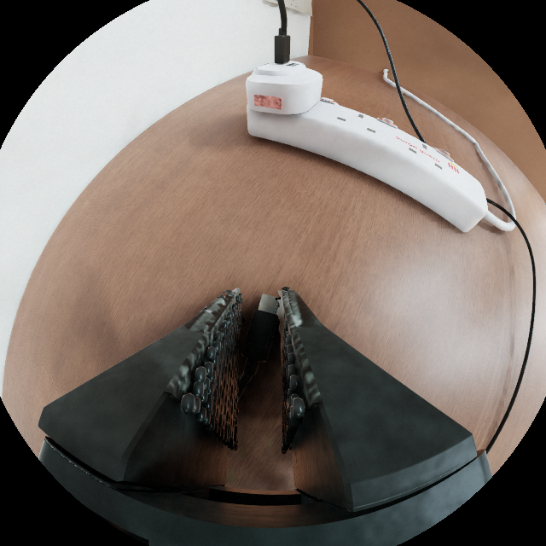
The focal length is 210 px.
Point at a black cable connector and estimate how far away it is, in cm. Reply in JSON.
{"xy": [268, 307], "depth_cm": 8.9}
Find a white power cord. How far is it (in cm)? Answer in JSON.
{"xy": [413, 96], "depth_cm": 21.6}
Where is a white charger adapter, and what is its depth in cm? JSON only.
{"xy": [270, 93], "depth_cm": 9.5}
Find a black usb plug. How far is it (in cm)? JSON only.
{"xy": [280, 49], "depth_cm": 7.9}
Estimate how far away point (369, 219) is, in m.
0.112
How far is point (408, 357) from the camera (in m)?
0.084
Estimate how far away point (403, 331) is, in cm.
8.8
